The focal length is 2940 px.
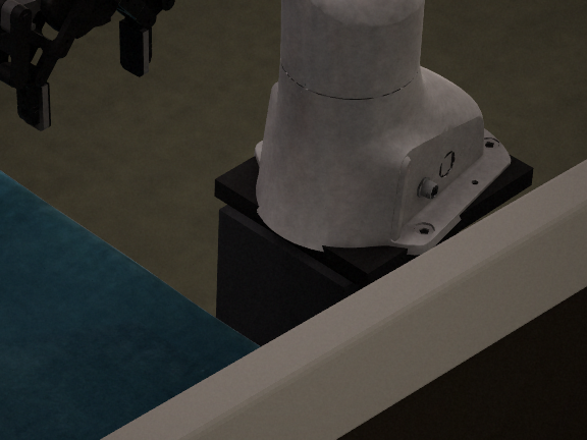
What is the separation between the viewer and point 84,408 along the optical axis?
2.203 m

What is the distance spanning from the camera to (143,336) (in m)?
2.271

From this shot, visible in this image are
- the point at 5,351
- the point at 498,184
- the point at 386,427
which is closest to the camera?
the point at 386,427

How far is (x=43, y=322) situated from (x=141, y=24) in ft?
1.171

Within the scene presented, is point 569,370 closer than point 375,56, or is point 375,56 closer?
point 569,370

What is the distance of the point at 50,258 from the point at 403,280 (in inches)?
64.44

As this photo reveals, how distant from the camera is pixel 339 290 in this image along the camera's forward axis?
7.668ft

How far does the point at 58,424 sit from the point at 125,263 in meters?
0.198

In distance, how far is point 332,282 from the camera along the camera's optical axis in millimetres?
2339

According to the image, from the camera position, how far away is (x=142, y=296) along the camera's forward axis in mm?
2310

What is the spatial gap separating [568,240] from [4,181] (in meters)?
1.698

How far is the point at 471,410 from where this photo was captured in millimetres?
765

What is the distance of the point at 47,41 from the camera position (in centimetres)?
194.7

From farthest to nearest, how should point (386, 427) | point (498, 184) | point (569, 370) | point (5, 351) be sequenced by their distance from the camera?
point (498, 184), point (5, 351), point (569, 370), point (386, 427)

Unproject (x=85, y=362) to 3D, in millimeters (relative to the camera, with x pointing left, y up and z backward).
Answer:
(159, -109, -2245)

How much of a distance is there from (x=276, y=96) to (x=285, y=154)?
53mm

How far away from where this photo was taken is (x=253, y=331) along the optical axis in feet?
8.025

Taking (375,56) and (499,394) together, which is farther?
(375,56)

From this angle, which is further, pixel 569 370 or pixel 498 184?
pixel 498 184

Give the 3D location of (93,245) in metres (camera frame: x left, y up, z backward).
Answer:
(0.161, -0.021, -2.358)

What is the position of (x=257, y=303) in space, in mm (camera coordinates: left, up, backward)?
(30, -68, -2424)

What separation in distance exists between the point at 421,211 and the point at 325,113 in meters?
0.141

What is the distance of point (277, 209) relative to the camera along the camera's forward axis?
235.8 cm
